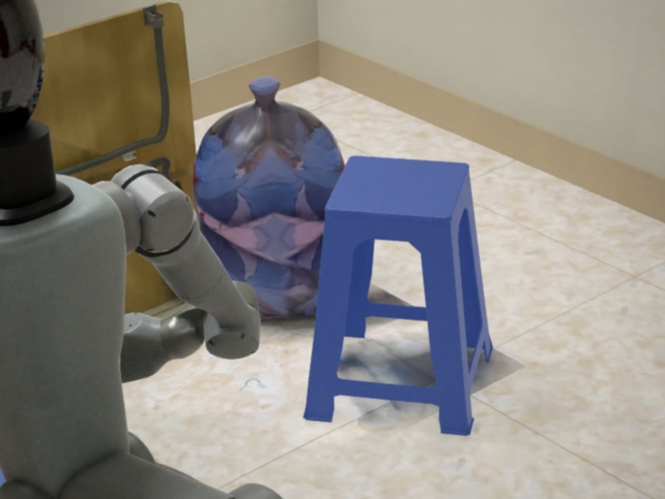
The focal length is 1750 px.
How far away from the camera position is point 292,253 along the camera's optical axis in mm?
3603

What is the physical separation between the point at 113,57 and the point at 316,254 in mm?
579

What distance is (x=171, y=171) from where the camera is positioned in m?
3.684

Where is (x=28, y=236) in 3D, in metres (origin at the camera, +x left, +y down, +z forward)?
(0.403, -0.018, 2.311)

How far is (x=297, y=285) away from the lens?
3641 mm

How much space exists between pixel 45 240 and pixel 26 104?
182 millimetres

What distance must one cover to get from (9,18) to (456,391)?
135.3 centimetres

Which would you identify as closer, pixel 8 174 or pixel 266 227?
pixel 8 174

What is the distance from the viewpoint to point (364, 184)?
3276 millimetres

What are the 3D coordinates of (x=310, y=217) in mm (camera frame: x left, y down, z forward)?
(45, -67, 3586)

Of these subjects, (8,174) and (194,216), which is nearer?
(8,174)

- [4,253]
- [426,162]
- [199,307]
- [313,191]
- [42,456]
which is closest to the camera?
[4,253]

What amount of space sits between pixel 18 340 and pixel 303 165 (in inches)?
50.62

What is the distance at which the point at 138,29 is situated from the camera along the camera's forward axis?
3.517 meters

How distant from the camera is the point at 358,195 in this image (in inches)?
127.38

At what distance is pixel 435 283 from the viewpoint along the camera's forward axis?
3.203 meters

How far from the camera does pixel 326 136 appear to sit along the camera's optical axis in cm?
360.7

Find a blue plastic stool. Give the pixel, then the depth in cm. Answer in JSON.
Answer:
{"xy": [390, 200], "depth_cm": 321.3}
